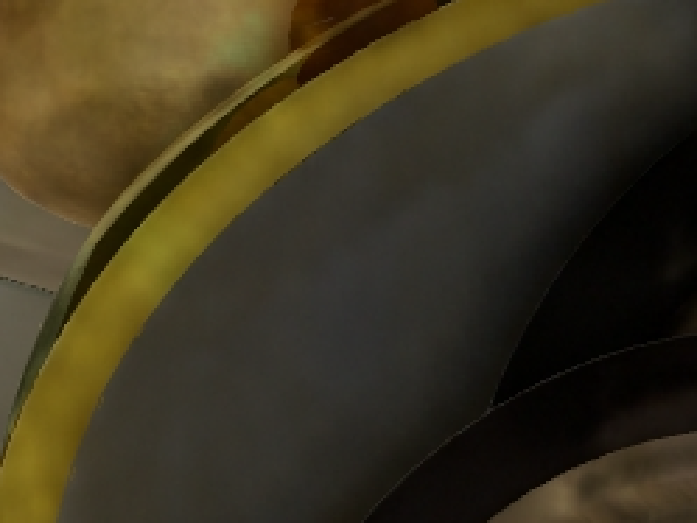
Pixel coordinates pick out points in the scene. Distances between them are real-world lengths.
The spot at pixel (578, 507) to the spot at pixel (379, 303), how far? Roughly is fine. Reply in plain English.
That's roughly 1 inch.
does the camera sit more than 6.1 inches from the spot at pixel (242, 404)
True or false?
true
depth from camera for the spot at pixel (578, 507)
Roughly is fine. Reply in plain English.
Around 8 inches.
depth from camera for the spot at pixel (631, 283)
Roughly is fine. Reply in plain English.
I'd estimate 8 inches.
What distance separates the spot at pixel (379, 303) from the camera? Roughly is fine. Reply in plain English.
8 inches from the camera.
